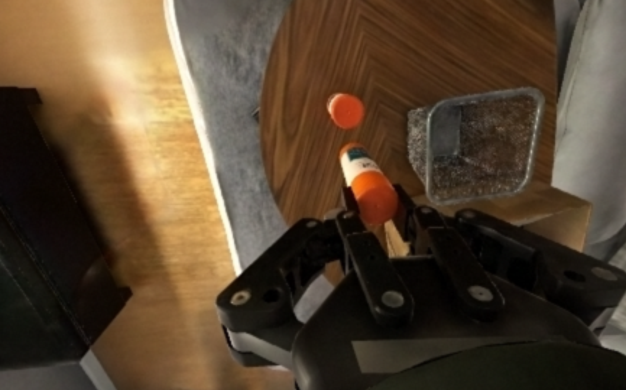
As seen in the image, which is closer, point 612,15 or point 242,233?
point 612,15

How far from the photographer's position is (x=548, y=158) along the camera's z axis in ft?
1.068

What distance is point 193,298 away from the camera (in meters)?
1.690

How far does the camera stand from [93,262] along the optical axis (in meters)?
1.391

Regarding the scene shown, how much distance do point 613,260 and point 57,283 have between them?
7.880 ft

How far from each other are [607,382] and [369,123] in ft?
1.008

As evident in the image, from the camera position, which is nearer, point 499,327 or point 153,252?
point 499,327

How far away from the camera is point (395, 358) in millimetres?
60

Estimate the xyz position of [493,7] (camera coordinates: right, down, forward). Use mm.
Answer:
(201, -207, 261)

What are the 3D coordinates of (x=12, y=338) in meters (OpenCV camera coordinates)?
(-1.291, 0.622, 1.182)

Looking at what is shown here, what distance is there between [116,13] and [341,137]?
4.240ft

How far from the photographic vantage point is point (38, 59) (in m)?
1.137

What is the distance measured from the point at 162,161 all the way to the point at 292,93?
4.097ft

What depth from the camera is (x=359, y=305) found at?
0.249 feet

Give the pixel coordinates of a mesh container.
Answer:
(430, 135)

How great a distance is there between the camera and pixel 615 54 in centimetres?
45.3

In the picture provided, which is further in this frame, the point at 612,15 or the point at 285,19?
the point at 612,15

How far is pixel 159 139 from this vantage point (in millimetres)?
1273
